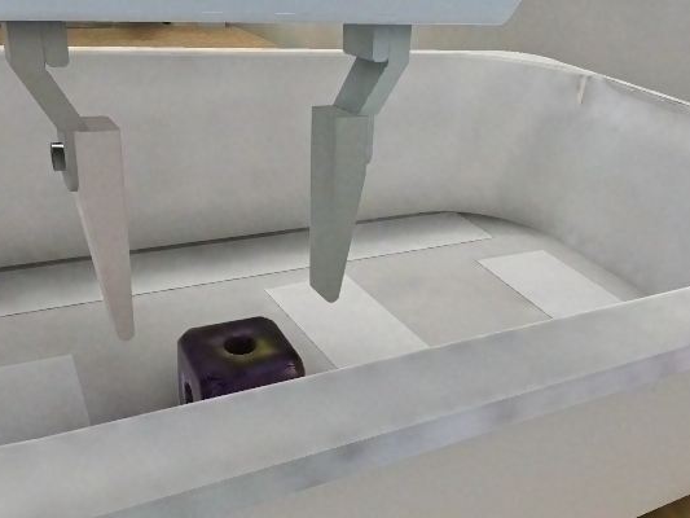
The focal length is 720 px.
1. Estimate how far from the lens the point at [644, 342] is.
15 cm
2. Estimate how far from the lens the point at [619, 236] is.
40 cm
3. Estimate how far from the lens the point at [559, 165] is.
44 cm
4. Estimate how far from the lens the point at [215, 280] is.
36 cm
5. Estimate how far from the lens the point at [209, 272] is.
36 cm
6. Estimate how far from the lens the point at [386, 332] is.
33 cm
